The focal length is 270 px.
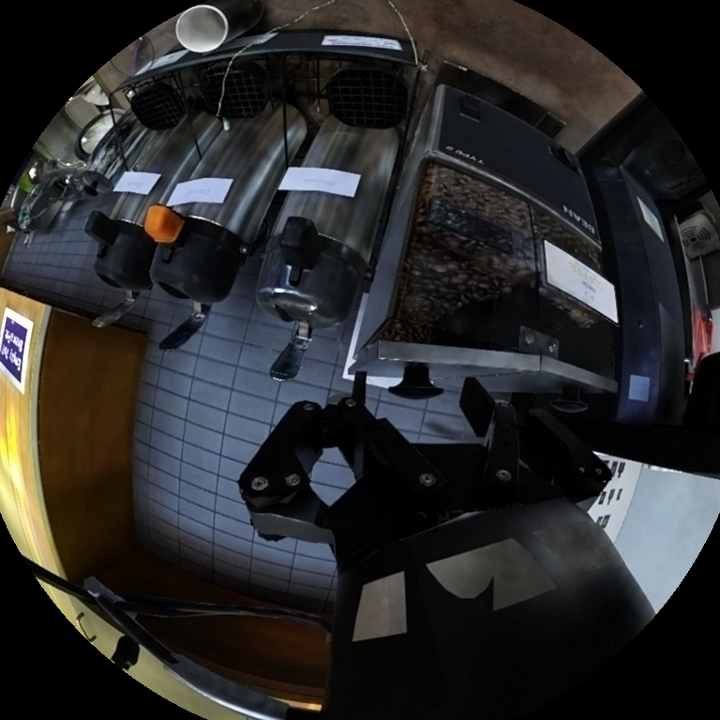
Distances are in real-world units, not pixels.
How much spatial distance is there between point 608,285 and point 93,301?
104.7 cm

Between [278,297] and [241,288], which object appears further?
[241,288]

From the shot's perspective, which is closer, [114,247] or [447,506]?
[447,506]

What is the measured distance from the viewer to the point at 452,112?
171mm

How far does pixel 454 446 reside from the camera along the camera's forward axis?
3.84 inches

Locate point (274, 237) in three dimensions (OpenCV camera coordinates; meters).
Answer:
(-0.109, -0.155, 0.305)

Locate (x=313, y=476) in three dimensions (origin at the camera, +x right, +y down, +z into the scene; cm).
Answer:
(-9.3, 23.4, 50.1)

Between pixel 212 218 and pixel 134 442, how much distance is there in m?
0.56

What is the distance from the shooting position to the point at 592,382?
154 millimetres

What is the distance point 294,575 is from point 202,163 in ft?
2.70

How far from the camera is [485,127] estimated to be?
17.4 centimetres

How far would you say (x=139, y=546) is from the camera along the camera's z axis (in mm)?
441

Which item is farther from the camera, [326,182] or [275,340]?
[275,340]

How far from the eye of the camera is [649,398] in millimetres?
175

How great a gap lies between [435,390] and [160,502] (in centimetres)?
69.6

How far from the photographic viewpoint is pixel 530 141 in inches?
7.15

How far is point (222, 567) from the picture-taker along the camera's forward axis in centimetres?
46.2

